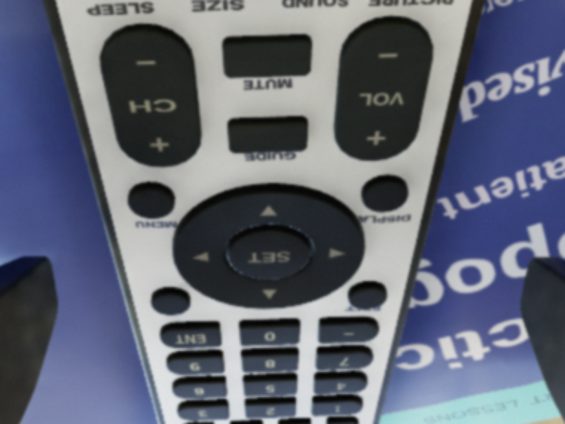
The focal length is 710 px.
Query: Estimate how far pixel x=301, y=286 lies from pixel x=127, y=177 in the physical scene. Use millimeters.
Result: Approx. 35 mm
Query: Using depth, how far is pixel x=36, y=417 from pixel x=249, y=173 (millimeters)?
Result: Approx. 129 mm
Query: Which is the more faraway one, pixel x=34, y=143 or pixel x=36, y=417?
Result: Pixel x=36, y=417
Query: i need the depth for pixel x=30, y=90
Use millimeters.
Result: Approx. 109 mm
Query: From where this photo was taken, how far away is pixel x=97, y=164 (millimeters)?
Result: Approx. 95 mm
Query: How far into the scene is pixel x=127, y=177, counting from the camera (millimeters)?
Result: Approx. 96 mm
